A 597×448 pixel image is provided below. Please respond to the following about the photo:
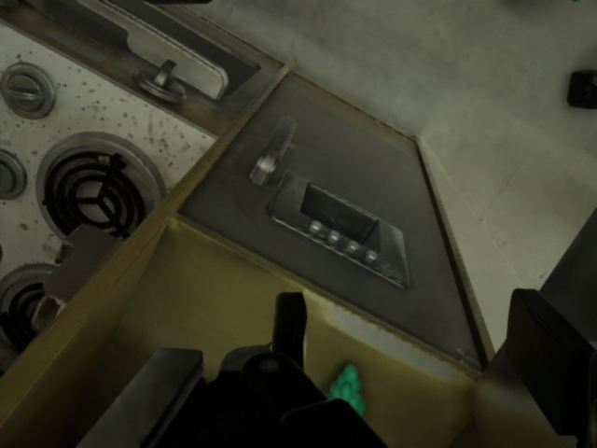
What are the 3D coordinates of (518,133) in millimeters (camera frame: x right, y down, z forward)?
(407, -167, 1083)

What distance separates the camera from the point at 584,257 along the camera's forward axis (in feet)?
1.12

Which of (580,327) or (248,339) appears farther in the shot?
(248,339)

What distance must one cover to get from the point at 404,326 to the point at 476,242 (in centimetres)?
78.9

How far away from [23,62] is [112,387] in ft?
1.03

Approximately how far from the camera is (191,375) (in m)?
0.11

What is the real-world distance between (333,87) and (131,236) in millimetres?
801

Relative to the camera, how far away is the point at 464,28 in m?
1.02

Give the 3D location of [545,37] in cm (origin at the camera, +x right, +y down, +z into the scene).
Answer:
(42.8, -32.3, 101.5)

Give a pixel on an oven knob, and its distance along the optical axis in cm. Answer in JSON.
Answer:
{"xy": [154, 78], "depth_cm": 57.1}

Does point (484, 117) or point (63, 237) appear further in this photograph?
point (484, 117)

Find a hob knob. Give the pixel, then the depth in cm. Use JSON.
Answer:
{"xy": [33, 99], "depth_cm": 54.0}

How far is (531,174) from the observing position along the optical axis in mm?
1109

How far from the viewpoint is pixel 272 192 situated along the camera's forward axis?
52.9 centimetres

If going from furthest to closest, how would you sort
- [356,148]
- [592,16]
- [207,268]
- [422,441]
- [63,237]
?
[592,16] → [356,148] → [63,237] → [422,441] → [207,268]

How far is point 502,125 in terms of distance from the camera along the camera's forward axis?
108.0 centimetres

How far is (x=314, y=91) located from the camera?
1000mm

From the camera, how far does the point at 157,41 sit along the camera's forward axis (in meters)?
0.66

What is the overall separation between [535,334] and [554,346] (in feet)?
0.03
